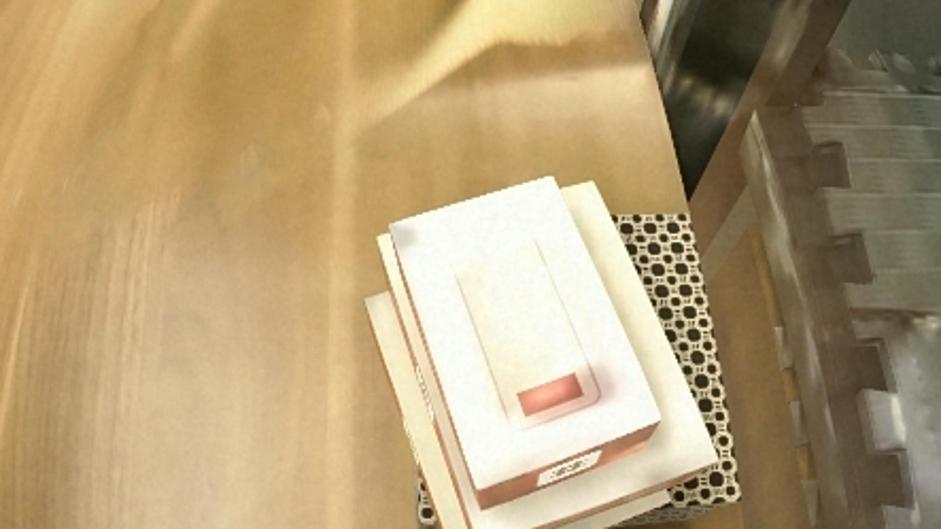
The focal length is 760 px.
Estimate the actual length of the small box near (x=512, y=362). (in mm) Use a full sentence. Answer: The estimated length of the small box near (x=512, y=362) is 74 mm.
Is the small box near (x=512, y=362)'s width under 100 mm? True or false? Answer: true
